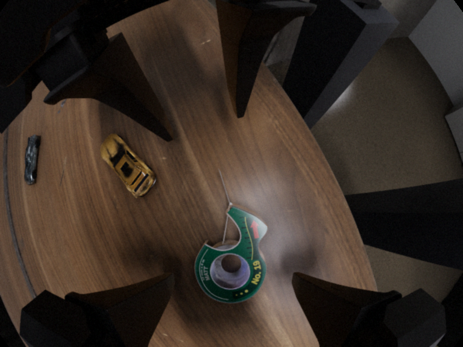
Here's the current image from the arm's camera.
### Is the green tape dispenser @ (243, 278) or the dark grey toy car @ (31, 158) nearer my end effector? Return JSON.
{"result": "green tape dispenser"}

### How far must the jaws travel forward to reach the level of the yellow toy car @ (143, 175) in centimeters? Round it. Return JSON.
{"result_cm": 4}

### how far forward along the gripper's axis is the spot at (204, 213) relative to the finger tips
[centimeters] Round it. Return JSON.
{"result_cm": 5}

